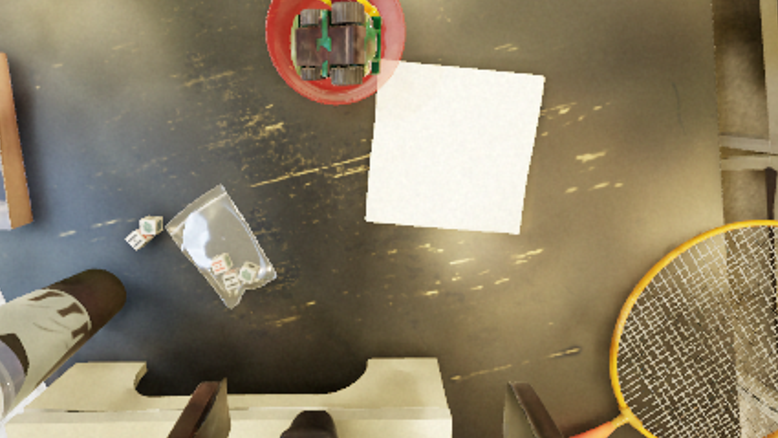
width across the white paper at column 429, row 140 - 6.5 in
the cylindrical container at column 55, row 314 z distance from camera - 12.7 in
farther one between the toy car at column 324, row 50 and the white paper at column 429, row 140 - the white paper
